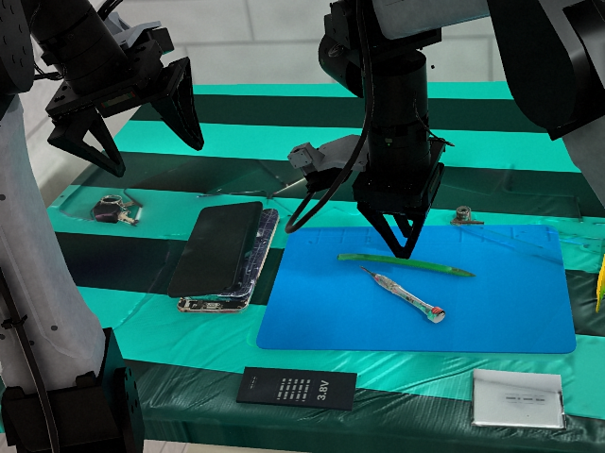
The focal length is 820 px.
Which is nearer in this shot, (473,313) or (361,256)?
(473,313)

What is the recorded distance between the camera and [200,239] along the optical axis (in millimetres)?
902

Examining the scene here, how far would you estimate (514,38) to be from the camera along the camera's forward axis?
0.46 meters

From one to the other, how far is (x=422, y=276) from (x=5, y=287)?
452mm

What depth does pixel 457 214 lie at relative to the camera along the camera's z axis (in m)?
0.89

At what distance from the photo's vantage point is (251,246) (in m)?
0.88

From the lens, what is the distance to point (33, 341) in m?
0.52

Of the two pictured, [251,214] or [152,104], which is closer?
[152,104]

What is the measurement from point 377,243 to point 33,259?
0.46 metres

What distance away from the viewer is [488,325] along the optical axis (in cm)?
75.6

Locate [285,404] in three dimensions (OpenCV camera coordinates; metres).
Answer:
(-0.014, 0.155, 0.711)

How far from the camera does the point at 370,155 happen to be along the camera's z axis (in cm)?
75.7

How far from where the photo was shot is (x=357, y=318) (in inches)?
31.03

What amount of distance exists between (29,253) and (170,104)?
250mm

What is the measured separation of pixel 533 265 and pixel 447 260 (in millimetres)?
85

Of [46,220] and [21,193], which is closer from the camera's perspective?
[21,193]

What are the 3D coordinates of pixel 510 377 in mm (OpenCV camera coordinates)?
(178, 129, 699)

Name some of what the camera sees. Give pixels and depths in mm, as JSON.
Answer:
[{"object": "purple patterned slab", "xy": [267, 220], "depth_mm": 928}, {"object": "green plastic spudger", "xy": [399, 260], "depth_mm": 838}, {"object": "phone housing", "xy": [209, 308], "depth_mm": 827}, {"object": "black phone battery", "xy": [274, 392], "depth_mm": 723}, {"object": "silver battery", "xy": [509, 402], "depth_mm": 677}]
